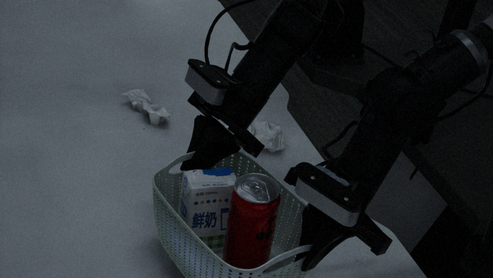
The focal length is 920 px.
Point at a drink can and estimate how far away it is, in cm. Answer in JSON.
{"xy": [252, 201], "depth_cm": 103.1}
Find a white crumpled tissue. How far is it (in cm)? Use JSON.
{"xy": [136, 98], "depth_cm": 150.4}
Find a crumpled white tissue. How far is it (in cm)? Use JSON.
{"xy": [269, 137], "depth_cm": 147.5}
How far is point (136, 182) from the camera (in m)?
1.339
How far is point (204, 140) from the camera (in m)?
1.164
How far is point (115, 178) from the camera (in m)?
1.340
